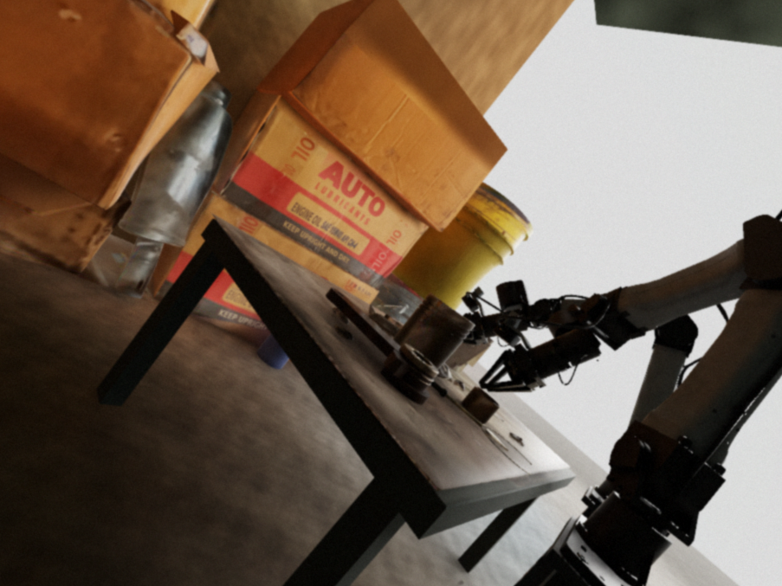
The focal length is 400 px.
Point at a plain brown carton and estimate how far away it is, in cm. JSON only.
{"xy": [342, 73], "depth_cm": 103.0}
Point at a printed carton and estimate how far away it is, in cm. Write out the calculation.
Pixel: (281, 186)
Endpoints: (282, 232), (346, 154)
Size in pixels = sqrt((346 - 282)^2 + (232 - 154)^2) = 101 px
Actual size ≈ 33.0 cm
Distance = focal length * actual size / size in pixels = 400 * 33.0 / 101 = 130.7 cm
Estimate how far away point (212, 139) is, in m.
1.124
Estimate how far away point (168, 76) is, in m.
0.792
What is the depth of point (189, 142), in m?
1.090
